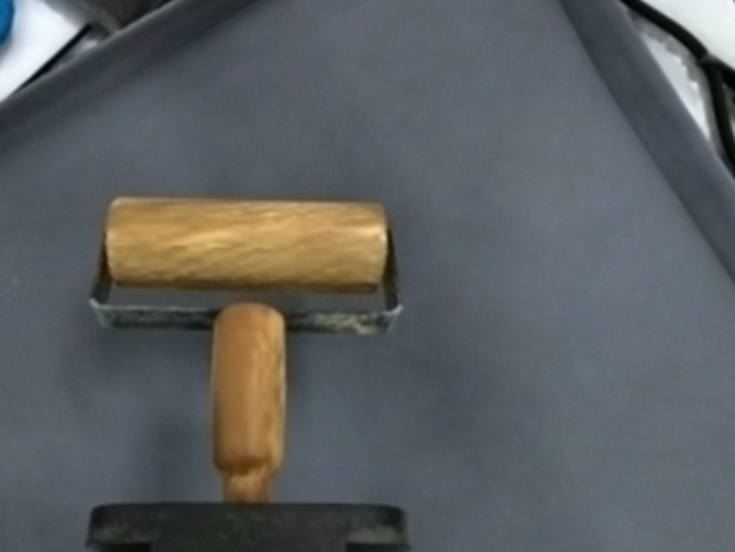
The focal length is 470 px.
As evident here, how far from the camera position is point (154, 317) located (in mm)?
172

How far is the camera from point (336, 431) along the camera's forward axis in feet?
0.874

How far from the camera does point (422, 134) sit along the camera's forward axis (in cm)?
31.7

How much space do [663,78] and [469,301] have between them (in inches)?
6.39

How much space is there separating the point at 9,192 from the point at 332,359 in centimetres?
22.0

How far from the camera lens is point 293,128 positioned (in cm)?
30.0

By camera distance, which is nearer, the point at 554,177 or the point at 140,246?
the point at 140,246

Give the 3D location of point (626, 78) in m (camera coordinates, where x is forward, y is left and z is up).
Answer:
(0.343, -0.140, 0.108)

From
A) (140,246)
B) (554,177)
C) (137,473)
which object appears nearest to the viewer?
(140,246)

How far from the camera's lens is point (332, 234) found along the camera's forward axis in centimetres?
19.6

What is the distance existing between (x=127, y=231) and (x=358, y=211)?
95mm

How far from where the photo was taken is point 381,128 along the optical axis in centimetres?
31.2

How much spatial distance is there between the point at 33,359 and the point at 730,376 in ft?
1.350

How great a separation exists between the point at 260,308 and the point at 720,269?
293 millimetres

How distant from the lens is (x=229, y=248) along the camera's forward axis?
0.185 m

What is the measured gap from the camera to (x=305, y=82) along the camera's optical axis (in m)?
0.308

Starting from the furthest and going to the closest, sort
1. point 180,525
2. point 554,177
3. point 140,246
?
point 554,177 > point 140,246 > point 180,525

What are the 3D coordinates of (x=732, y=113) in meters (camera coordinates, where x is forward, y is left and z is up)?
(0.367, -0.208, 0.090)

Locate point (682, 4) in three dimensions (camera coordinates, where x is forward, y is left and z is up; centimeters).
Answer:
(37.5, -17.9, 15.8)

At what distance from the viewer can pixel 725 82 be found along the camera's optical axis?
1.199ft

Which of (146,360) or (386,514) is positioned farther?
(146,360)

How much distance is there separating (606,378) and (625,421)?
0.089ft
